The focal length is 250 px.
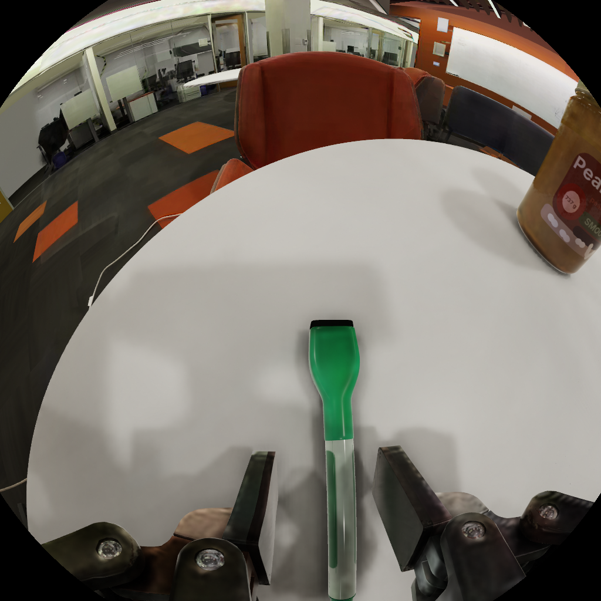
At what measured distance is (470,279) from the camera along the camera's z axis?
0.408 feet

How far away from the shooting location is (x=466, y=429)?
8.1 centimetres

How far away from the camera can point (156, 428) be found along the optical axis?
0.09m

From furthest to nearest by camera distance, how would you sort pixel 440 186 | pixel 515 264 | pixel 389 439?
1. pixel 440 186
2. pixel 515 264
3. pixel 389 439

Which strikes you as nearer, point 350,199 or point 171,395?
point 171,395

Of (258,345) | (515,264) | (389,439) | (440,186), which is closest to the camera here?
(389,439)

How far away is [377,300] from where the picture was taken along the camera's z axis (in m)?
0.12

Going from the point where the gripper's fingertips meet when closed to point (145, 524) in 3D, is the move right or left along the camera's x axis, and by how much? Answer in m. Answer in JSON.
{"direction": "left", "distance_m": 0.076}

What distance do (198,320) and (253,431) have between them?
59mm

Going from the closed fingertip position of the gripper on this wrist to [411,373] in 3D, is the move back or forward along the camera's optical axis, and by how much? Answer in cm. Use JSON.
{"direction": "forward", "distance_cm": 3.0}

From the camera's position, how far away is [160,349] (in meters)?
0.10

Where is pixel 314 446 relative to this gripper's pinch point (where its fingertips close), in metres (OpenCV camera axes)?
(-0.003, 0.000, 0.016)

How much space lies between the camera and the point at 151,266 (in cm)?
13.3

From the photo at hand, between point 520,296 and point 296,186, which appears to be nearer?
point 520,296

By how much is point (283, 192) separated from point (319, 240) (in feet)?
0.19

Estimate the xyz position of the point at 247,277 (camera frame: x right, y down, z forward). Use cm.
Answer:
(-2.8, -1.2, 12.6)

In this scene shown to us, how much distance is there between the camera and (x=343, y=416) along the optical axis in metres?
0.08

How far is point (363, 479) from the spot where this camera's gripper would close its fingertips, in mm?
21

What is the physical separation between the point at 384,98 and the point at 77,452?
0.94 meters

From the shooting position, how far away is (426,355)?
0.10 m

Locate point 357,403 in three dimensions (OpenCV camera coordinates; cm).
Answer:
(2.3, 4.2, 9.2)

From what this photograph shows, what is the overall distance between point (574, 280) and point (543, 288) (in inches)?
2.90

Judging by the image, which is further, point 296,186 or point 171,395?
point 296,186

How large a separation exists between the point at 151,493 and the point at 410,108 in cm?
87.4

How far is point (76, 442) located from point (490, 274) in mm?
263

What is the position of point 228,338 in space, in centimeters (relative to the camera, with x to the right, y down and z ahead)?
(-3.3, 1.8, 10.8)

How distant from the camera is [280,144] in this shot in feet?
2.13
